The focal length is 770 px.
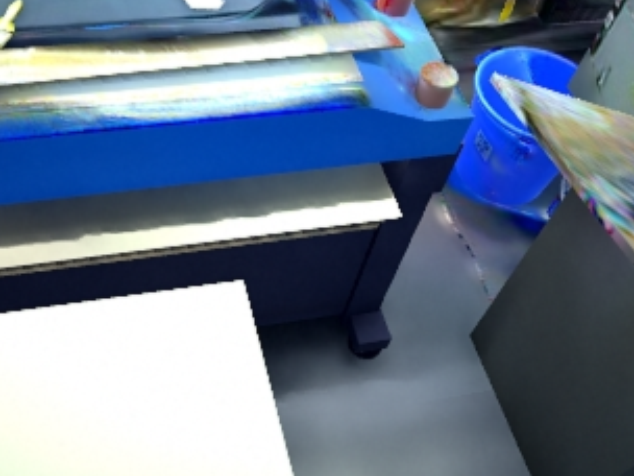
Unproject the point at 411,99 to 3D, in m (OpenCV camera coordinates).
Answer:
(0.230, -0.339, 1.916)

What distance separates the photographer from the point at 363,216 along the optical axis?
2.032m

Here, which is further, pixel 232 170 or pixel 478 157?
pixel 478 157

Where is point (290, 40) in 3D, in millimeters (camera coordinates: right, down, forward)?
(-62, -474, 1852)

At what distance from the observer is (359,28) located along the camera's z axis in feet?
6.296

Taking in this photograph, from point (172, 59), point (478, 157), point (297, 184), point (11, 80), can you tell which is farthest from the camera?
point (478, 157)

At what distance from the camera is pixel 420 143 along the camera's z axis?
195.9 centimetres

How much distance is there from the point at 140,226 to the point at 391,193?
26.36 inches

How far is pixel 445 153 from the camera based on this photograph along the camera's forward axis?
202.6cm

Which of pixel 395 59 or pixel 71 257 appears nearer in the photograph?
pixel 71 257

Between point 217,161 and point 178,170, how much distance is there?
95 mm

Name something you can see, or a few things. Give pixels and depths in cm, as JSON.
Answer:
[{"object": "long wooden board", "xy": [234, 44], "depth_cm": 181.2}]

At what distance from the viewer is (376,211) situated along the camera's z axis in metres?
2.048

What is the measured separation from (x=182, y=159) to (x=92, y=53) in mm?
319

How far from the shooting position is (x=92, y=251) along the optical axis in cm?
182.7

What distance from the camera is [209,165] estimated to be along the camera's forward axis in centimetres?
180.5

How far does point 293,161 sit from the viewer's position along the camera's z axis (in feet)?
6.167

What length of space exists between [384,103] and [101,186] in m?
0.692
